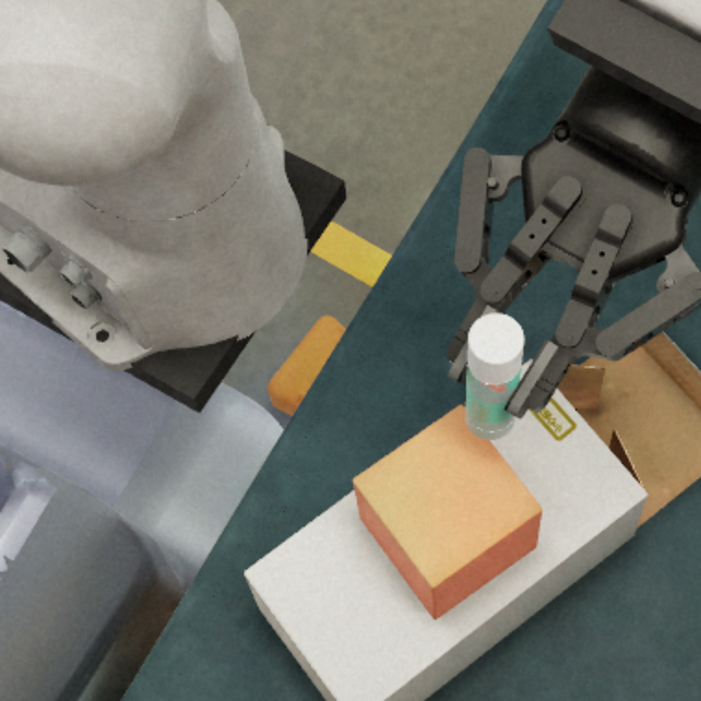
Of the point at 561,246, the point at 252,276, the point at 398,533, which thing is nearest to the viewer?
the point at 561,246

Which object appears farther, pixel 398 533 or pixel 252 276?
pixel 252 276

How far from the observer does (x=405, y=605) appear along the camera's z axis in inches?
34.69

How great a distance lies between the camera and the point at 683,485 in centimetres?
97.8

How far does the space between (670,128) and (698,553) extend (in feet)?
1.058

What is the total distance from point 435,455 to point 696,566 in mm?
213

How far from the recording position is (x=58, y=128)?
667 millimetres

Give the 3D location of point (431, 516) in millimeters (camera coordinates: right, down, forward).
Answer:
(40, 82, 827)

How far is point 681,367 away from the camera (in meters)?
0.995

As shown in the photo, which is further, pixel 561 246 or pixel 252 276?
pixel 252 276

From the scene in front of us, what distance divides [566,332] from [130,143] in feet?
0.705

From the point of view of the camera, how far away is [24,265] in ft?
3.234

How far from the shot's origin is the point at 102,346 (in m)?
1.012

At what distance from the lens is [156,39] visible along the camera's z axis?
2.217 ft

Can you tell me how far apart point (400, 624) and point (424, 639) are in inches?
0.58

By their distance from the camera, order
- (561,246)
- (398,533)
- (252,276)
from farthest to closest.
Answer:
(252,276) > (398,533) > (561,246)

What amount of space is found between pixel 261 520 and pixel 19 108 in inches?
15.32

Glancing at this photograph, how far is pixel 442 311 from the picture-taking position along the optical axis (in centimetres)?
103.4

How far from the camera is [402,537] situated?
82.4 centimetres

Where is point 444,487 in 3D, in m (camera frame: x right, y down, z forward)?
(0.047, 0.068, 0.832)

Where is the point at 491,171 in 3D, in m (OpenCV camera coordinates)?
(0.066, -0.085, 0.781)

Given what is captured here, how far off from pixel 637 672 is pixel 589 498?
116mm
